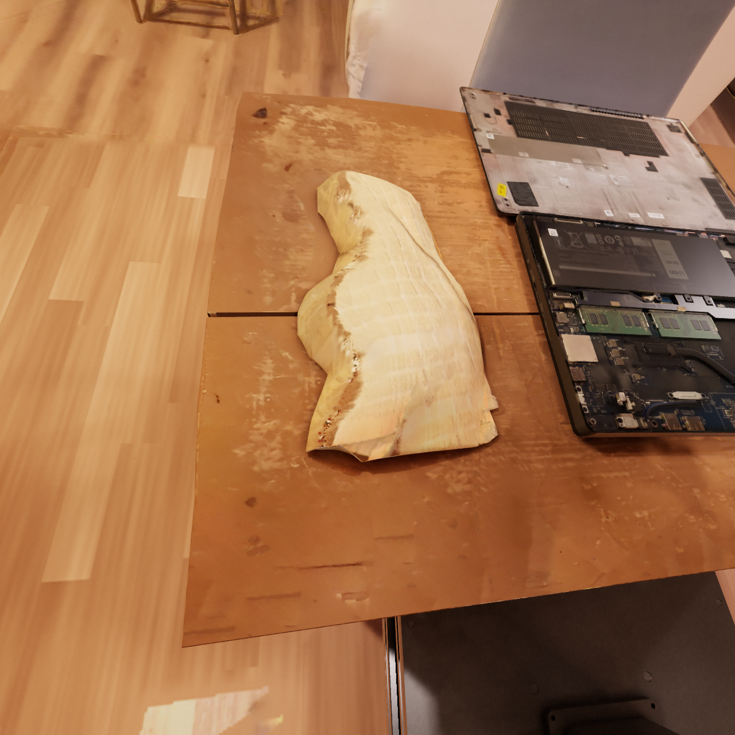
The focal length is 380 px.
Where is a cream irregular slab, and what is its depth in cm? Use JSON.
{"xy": [429, 372], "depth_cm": 29.1}
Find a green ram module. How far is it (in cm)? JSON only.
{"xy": [667, 325], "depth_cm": 37.5}
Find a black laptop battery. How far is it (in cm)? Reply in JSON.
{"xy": [702, 270], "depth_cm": 41.7}
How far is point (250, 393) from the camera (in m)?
0.30
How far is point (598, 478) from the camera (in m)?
0.31
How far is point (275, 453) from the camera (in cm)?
28.0
